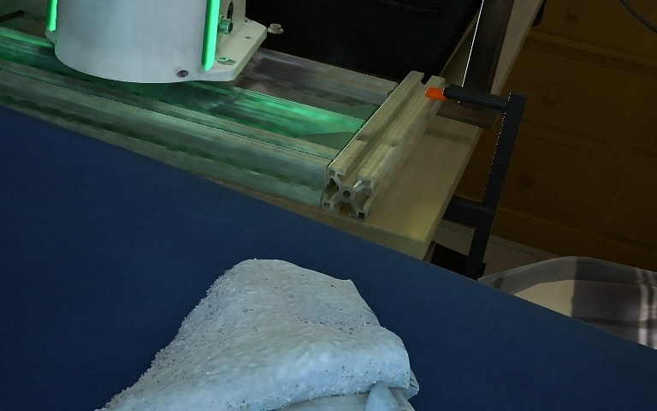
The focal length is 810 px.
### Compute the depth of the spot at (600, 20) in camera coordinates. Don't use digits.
one hundred ninety-nine centimetres

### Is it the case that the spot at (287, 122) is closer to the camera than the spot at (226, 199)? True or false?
false

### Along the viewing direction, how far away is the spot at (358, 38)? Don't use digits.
ninety-two centimetres

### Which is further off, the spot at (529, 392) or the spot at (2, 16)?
the spot at (2, 16)

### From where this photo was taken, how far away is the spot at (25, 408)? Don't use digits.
twenty-nine centimetres

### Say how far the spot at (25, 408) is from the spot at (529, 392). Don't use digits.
twenty centimetres

